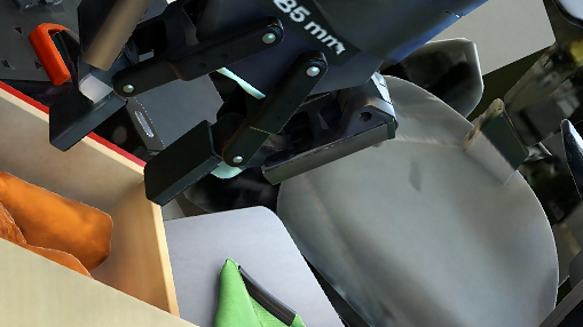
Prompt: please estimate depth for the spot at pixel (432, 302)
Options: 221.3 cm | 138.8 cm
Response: 138.8 cm

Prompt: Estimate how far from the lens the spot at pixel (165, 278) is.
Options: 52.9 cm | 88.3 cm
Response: 52.9 cm

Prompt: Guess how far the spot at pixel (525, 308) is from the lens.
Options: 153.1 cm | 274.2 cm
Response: 153.1 cm

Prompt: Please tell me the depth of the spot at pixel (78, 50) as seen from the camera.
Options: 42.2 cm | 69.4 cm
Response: 69.4 cm

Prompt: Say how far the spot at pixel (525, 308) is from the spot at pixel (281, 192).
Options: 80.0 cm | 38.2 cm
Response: 38.2 cm

